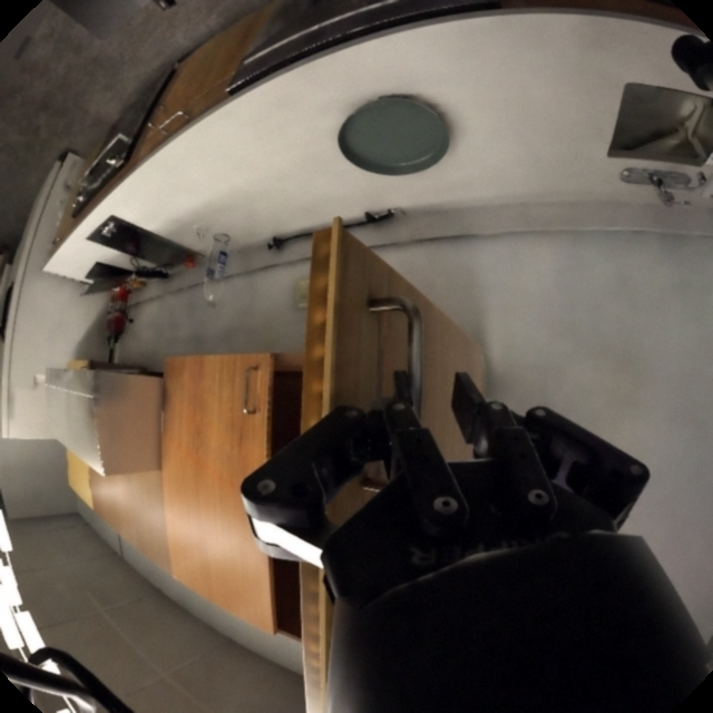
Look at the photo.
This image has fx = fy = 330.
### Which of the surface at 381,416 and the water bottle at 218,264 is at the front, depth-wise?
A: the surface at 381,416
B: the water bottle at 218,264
A

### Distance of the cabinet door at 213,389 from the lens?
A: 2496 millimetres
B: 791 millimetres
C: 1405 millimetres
B

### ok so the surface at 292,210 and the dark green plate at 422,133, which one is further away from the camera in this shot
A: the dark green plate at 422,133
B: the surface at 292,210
B

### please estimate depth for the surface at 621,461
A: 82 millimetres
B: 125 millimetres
A

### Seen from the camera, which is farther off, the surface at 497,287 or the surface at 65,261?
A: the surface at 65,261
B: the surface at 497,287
A

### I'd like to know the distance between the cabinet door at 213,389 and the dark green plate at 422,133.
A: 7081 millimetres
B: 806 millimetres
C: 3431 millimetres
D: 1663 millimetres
B

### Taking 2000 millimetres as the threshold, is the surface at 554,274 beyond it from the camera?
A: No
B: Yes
A

